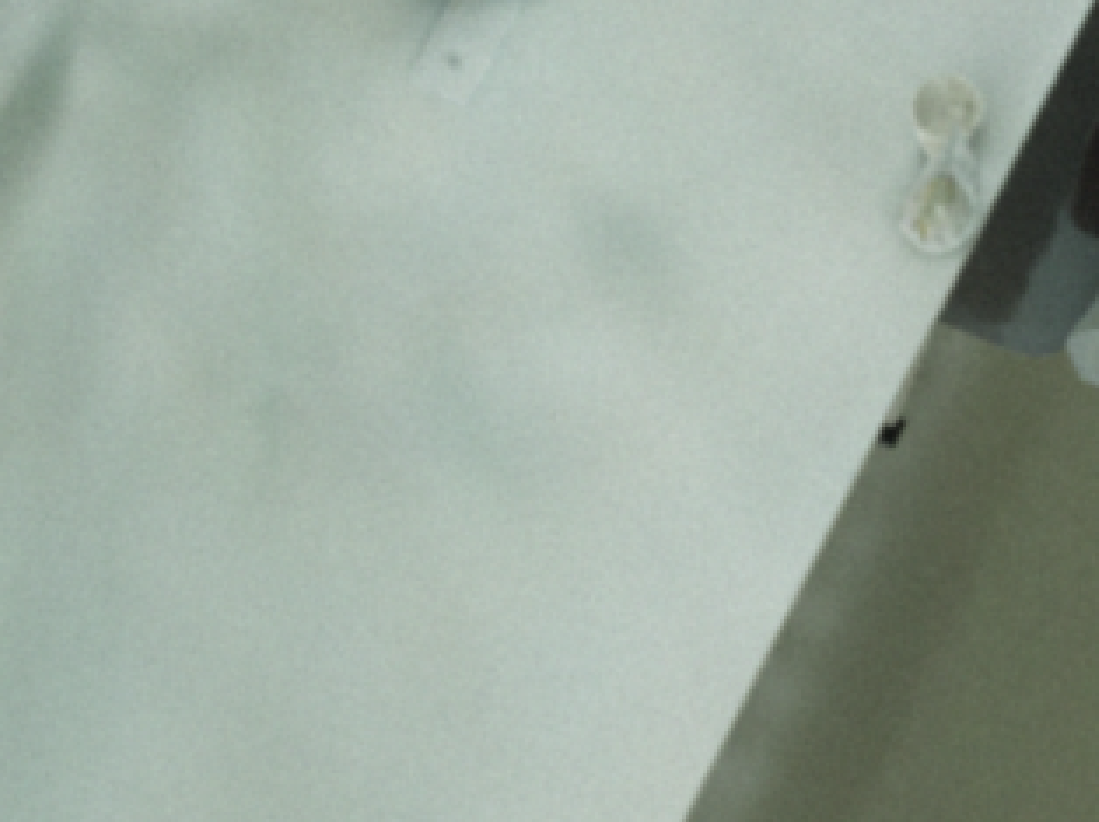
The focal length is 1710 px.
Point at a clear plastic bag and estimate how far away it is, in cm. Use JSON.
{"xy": [936, 194], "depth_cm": 155.8}
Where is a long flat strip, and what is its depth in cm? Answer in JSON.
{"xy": [481, 12], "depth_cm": 181.1}
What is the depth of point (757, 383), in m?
1.696
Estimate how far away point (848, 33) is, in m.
1.745
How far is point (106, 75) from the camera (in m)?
1.870
